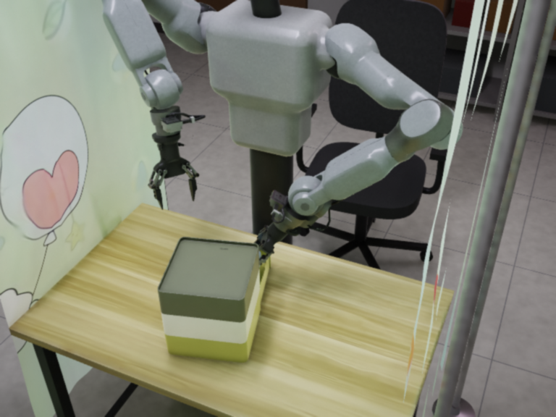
1. What's the depth to the surface at 70,289, in centimeters?
Estimated at 176 cm.
2. Looking at this photo, what's the depth of the surface at 395,24, in centimeters?
I'd say 257 cm.
3. depth from camera for the surface at 503,347
I need it in centimeters.
Maybe 255 cm.
4. So how far is the surface at 70,289 from the surface at 186,182, in centimeters?
Estimated: 179 cm.
5. Tell me which of the surface at 186,182 and the surface at 295,416 sits nearer to the lens.
The surface at 295,416 is closest.
6. The surface at 310,312 — depth, in centimeters?
That's 168 cm.
7. What is the distance between the camera and the surface at 263,237, in centimeters?
I'd say 171 cm.
